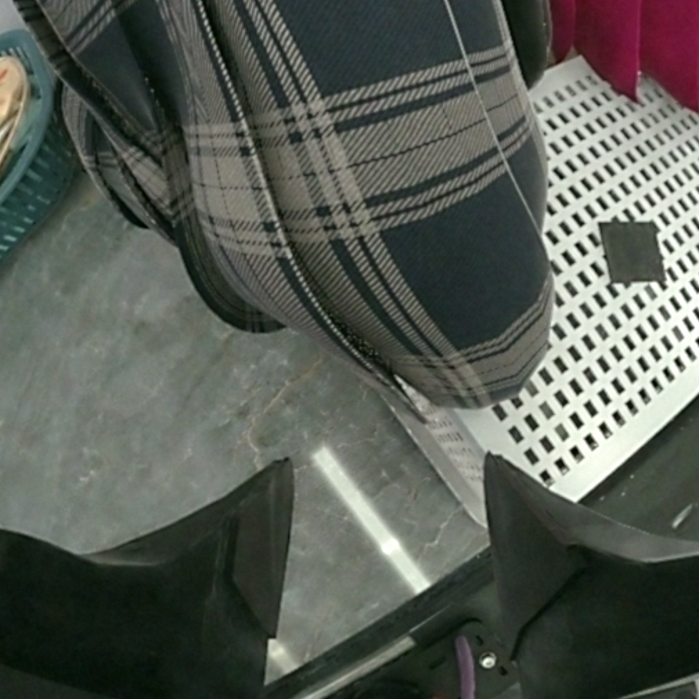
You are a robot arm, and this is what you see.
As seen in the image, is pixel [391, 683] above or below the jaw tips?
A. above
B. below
B. below

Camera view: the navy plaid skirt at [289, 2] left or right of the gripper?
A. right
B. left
B. left

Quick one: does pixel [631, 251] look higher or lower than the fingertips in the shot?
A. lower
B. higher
B. higher

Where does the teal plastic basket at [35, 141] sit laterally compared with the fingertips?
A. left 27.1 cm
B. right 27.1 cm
A. left 27.1 cm

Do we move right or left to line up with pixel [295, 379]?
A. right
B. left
B. left

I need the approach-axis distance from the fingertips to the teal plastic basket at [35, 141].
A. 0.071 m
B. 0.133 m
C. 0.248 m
C. 0.248 m

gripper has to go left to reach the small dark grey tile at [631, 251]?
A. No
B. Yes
A. No

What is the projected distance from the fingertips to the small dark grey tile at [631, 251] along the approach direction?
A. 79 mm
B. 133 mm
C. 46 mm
B. 133 mm

